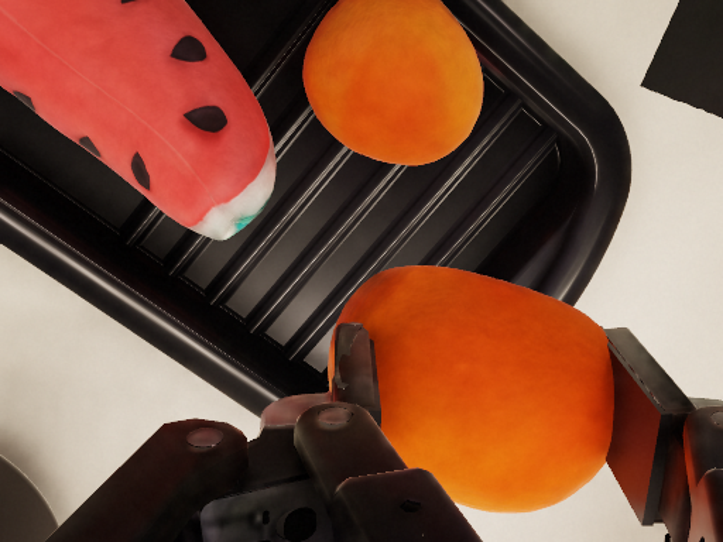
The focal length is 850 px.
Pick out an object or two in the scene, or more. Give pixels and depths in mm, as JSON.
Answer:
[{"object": "orange fruit", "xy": [410, 116], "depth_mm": 238}]

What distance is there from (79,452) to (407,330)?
208 millimetres

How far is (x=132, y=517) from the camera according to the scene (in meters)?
0.100

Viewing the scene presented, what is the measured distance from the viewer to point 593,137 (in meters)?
0.265

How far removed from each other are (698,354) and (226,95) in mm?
211

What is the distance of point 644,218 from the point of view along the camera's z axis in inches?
12.20

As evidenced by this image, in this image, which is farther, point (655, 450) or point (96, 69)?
point (96, 69)

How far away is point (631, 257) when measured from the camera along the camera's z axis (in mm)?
315

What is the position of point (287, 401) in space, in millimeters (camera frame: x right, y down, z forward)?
(-12, 22, 140)

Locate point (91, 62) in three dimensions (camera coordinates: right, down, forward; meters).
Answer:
(-0.070, -0.054, 0.221)

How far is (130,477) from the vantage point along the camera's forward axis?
10.8 cm

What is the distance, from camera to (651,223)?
1.020 feet

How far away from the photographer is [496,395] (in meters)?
0.150

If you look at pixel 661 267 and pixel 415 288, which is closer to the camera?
pixel 415 288

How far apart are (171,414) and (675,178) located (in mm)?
204

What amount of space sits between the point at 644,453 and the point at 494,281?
0.136ft

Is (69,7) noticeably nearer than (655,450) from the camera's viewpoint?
No

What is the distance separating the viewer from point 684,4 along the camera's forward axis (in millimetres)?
286
